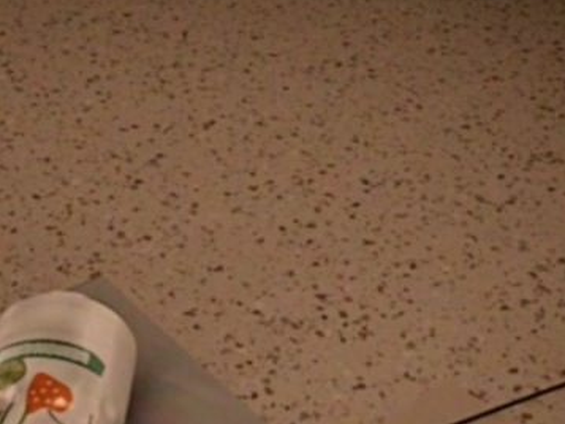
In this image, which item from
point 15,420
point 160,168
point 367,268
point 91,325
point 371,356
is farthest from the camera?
point 160,168

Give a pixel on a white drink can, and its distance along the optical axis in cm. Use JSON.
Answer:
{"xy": [29, 366], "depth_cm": 41.8}

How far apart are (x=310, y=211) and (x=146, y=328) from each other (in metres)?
1.561

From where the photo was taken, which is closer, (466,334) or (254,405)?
(254,405)

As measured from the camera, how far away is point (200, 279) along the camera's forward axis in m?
1.893

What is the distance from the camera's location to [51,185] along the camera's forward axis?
210.4cm

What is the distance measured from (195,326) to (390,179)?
0.630 metres

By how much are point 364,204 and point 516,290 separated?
14.64 inches

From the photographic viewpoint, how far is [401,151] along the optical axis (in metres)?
2.302

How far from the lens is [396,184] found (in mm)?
2192

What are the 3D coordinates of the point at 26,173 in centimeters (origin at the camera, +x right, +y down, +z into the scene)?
(-53.7, -8.1, 213.5)

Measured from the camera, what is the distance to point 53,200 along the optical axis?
6.771ft

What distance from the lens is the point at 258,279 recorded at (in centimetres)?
190.4

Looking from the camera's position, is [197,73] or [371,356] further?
[197,73]

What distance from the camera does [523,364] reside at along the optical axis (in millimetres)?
1764

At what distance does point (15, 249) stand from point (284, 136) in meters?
0.686

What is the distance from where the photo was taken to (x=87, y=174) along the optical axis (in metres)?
2.145

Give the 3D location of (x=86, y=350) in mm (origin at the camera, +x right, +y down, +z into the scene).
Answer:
(-83, 59, 432)
